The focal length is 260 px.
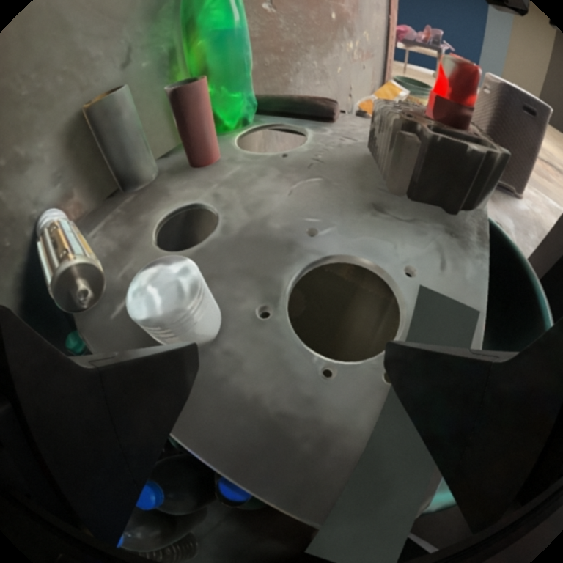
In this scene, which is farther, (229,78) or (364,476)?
(229,78)

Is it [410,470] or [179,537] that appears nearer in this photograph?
[410,470]

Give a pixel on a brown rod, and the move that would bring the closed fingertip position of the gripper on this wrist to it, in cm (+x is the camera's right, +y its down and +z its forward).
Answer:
(272, 108), offset (-1.8, -29.1, 24.0)

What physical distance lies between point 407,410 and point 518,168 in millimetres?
1298

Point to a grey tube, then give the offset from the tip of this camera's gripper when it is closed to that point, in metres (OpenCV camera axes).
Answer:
[125,163], offset (-0.171, -0.155, 0.132)

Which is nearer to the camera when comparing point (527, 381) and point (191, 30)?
point (527, 381)

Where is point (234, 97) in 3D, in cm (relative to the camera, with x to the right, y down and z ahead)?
(-6.2, -23.9, 27.5)

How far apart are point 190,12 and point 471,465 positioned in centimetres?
40.7

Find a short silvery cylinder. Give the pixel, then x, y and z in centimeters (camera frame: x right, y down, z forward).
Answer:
[160,310], at (-5.8, 1.4, 11.6)

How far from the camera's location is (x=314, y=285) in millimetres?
435

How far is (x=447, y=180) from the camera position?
0.19 metres

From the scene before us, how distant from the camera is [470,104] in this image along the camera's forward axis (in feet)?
0.49

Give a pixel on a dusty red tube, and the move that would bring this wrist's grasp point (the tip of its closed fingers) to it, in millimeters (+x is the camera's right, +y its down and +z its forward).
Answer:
(190, 110), offset (-94, -198, 115)

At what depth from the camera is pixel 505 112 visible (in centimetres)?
58.1

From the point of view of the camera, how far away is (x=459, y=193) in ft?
0.60

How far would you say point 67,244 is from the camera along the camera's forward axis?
0.500ft

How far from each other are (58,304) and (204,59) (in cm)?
30.6

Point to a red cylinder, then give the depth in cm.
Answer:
[465,79], 13.2 cm

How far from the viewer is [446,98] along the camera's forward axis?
0.513 ft

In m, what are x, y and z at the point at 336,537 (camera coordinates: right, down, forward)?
(0.028, 0.129, 0.083)

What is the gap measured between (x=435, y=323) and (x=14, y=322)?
187mm

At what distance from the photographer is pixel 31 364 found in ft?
0.08
